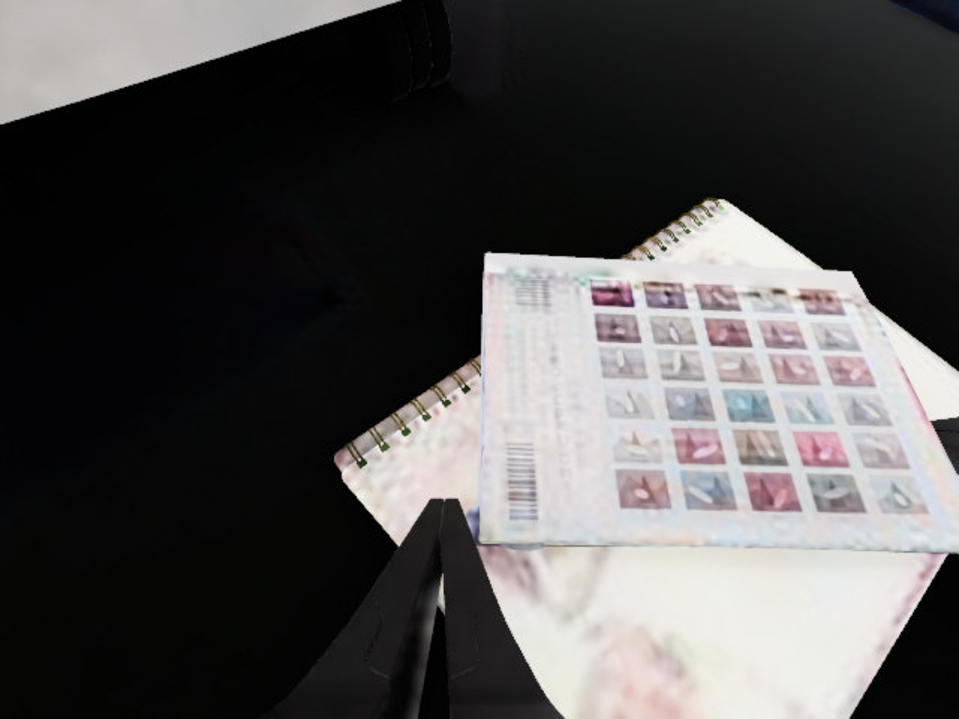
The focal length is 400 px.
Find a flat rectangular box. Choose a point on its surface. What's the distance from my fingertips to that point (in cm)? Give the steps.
Where the fingertips would meet: pixel (444, 510), depth ≈ 12.0 cm
Flat rectangular box: pixel (800, 391), depth ≈ 13.2 cm
Forward = object depth - fingertip depth = 13.2 - 12.0 = 1.2 cm
Right of the fingertips ≈ 11.7 cm
Down from the fingertips ≈ -3.5 cm
Distance = √(forward² + right² + down²) = √(1.2² + 11.7² + (-3.5)²) = 12.3 cm
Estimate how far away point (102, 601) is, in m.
0.12
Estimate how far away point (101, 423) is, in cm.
14.0
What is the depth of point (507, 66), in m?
0.25
